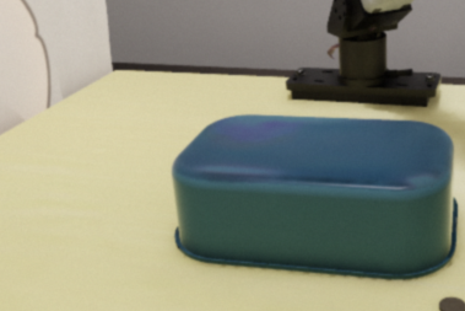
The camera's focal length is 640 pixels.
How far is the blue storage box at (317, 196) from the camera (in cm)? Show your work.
Physical size ≈ 21.9 cm
Opposite edges: (174, 191), (456, 202)
Size in the image = √((456 − 174)² + (202 − 191)²) = 282 px
Distance = focal length × physical size ÷ size in the image = 640 × 21.9 ÷ 282 = 49.7 cm
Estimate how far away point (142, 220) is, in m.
0.585
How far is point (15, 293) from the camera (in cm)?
49.3
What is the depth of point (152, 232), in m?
0.565
